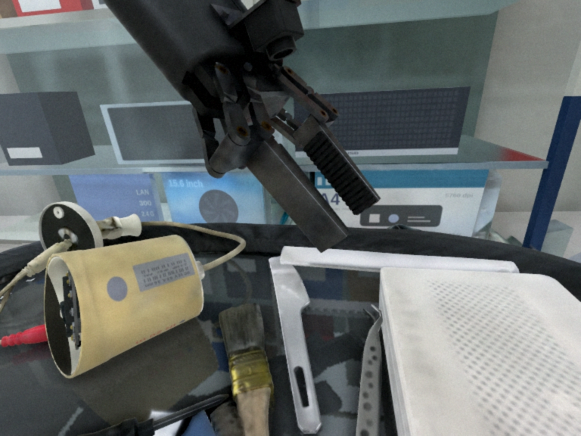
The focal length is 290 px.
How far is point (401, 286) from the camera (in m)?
0.177
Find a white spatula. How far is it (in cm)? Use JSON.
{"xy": [293, 288], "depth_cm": 22.5}
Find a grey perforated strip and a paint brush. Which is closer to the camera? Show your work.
Grey perforated strip: at (373, 374), depth ≈ 14.8 cm
Paint brush: at (247, 320), depth ≈ 18.0 cm
Compare the depths: 14.8 < 18.0
Closer to the camera: grey perforated strip
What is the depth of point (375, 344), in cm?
16.3
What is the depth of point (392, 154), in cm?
84.4
